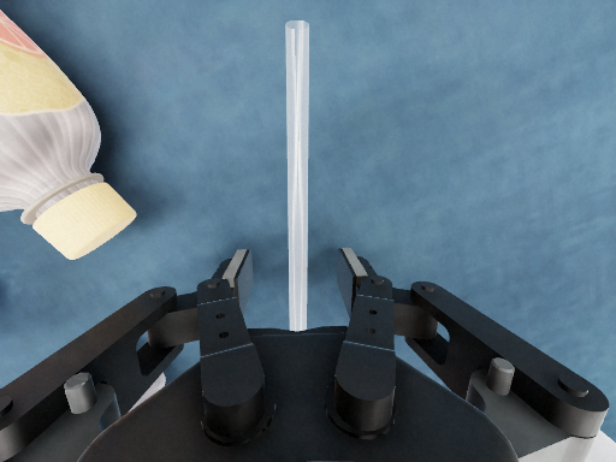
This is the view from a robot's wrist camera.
What's the camera's distance to the clear straw at column 300, row 173?
I'd estimate 141 mm.
If I'm looking through this camera, how far away is the point at column 564, row 182?
Close to 160 mm.
Looking at this photo, what's the depth of the point at column 94, row 170?
Maybe 145 mm.
